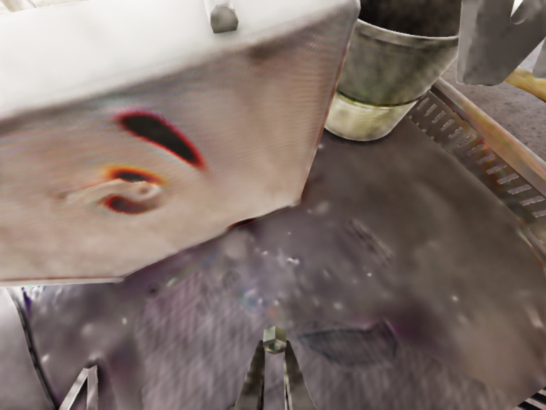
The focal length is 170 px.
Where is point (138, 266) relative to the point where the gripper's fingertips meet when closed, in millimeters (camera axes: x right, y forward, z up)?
(-196, 147, -7)

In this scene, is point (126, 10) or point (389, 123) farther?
point (389, 123)

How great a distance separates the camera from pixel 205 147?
103mm

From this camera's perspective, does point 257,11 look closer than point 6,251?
Yes

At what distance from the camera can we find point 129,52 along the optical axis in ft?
0.215

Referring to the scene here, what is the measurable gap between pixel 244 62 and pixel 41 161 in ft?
0.311

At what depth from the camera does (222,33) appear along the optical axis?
0.070 m

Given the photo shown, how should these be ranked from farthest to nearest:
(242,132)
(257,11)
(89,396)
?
1. (89,396)
2. (242,132)
3. (257,11)

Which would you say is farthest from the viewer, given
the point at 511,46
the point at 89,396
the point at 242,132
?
the point at 89,396

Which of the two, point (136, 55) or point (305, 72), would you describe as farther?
point (305, 72)

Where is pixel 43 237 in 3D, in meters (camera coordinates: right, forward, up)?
(-0.156, 0.115, -0.022)

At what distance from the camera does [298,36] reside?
79 millimetres

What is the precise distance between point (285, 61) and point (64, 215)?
156 millimetres

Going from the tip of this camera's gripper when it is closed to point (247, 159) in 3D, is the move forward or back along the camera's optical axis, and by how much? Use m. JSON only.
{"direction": "forward", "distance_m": 0.034}

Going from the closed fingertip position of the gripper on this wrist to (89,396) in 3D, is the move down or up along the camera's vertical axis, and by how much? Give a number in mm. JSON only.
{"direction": "down", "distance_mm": 150}

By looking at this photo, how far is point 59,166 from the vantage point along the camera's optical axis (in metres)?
0.074

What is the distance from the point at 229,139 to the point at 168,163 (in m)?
0.039

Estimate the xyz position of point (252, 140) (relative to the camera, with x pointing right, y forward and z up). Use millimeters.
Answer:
(-14, 118, 45)

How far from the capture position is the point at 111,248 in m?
0.168

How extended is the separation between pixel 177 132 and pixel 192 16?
1.99 inches

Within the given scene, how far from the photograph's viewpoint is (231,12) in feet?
0.217

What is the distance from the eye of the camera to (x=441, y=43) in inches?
6.67

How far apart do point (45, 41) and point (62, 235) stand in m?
0.119

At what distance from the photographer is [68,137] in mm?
66

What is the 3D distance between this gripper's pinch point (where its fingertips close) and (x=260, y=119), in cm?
13.6

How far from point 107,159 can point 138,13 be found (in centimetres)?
6.8

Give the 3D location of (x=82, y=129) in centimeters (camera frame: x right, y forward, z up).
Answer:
(-7.5, 6.6, 3.0)
